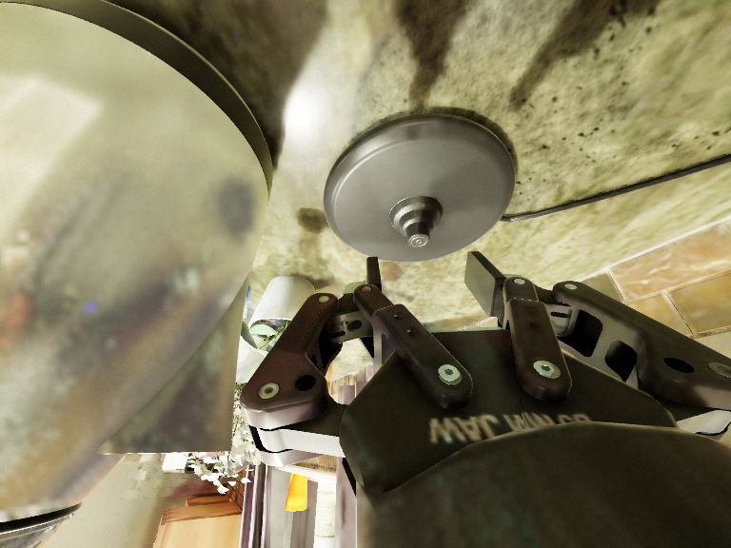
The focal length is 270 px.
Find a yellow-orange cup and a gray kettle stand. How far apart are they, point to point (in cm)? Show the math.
Yellow-orange cup: pixel (296, 485), depth ~ 105.8 cm
Gray kettle stand: pixel (403, 212), depth ~ 22.5 cm
Difference across the image ~ 92.1 cm
Depth difference = 105.8 - 22.5 = 83.3 cm
Distance = sqrt(difference across the image**2 + depth difference**2) = sqrt(92.1**2 + 83.3**2) = 124.2 cm
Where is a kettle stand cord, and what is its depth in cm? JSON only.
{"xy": [693, 168], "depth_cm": 21.0}
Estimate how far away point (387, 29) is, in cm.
14.2
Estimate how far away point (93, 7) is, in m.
0.118
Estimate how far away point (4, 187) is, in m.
0.078
